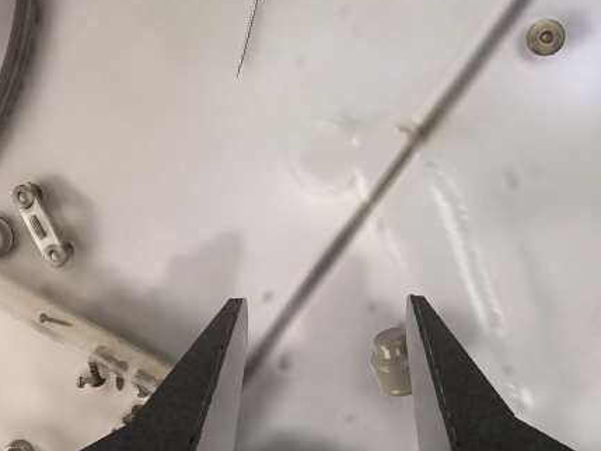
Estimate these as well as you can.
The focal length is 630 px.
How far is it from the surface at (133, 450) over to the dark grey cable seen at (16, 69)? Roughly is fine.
0.12 m

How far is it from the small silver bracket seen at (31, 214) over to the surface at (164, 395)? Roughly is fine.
0.11 m

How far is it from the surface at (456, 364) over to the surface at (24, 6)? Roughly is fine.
0.13 m

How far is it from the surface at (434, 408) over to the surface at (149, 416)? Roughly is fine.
0.03 m

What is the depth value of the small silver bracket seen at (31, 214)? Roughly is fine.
0.16 m

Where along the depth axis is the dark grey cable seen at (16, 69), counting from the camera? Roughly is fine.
0.15 m

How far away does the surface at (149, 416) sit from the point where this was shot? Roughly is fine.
0.06 m

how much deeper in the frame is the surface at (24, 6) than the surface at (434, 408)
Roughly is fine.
0.08 m

